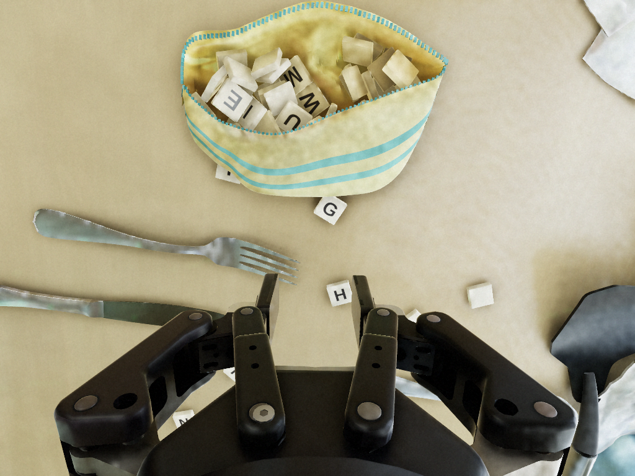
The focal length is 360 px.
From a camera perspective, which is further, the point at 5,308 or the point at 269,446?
the point at 5,308

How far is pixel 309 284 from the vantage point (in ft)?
0.995

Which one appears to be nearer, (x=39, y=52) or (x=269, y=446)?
(x=269, y=446)

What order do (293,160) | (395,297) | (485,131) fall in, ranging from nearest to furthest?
(293,160)
(485,131)
(395,297)

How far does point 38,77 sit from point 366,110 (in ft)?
0.743

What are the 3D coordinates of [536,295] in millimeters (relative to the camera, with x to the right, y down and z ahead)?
(187, 50, 308)

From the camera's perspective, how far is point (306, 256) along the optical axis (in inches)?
11.60

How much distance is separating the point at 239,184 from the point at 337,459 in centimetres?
23.9

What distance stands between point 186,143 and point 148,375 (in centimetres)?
19.5

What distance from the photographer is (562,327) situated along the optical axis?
0.958ft

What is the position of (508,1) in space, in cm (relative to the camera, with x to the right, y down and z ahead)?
(12.4, -15.3, 23.3)

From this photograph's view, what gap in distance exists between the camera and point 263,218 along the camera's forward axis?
0.930ft

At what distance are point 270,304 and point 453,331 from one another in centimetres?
7.3

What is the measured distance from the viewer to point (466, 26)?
0.238m

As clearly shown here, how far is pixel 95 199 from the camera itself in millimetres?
278

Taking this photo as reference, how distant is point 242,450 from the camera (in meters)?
0.086

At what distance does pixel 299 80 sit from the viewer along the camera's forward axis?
23.5 cm
